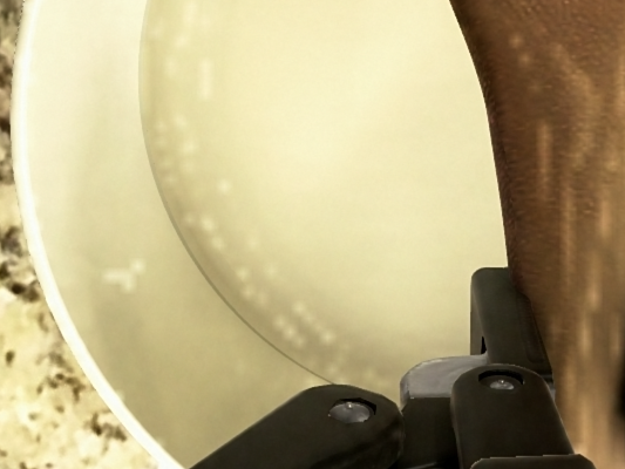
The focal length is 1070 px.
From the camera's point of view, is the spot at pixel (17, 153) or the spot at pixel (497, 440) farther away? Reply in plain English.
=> Between the spot at pixel (497, 440) and the spot at pixel (17, 153), the greater distance from the camera belongs to the spot at pixel (17, 153).
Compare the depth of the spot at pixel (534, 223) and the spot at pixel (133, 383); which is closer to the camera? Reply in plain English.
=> Depth-wise, of the spot at pixel (534, 223) and the spot at pixel (133, 383), the nearer is the spot at pixel (534, 223).
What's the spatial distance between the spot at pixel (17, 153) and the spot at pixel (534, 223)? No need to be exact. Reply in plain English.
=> The straight-line distance between the spot at pixel (17, 153) and the spot at pixel (534, 223) is 15 centimetres.
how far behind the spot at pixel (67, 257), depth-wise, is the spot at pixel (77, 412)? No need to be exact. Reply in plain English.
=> Depth-wise, the spot at pixel (77, 412) exceeds the spot at pixel (67, 257) by 13 centimetres.
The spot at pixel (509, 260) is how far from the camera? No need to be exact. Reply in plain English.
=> The z-distance from the camera to the spot at pixel (509, 260) is 16 centimetres.
